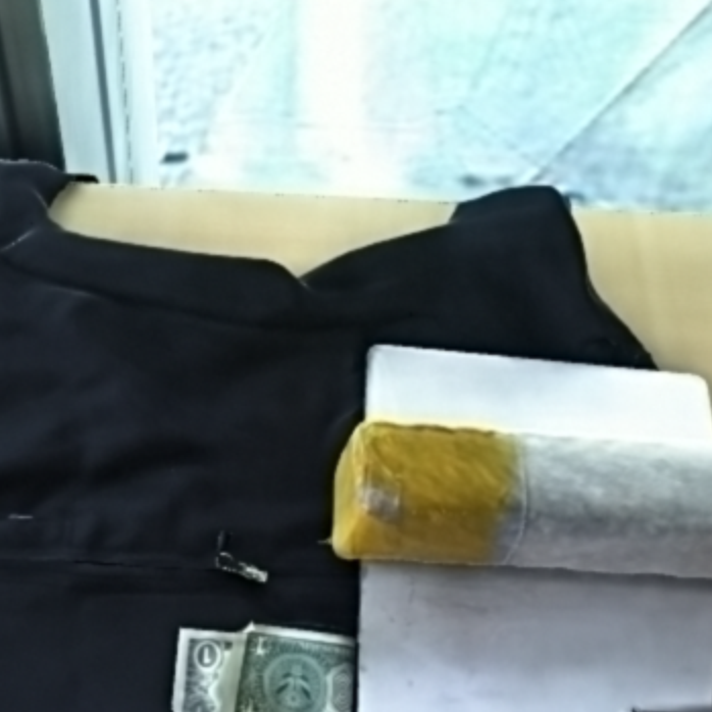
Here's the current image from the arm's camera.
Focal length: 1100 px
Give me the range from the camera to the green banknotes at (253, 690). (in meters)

0.522

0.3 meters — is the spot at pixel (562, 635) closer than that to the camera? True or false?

False.

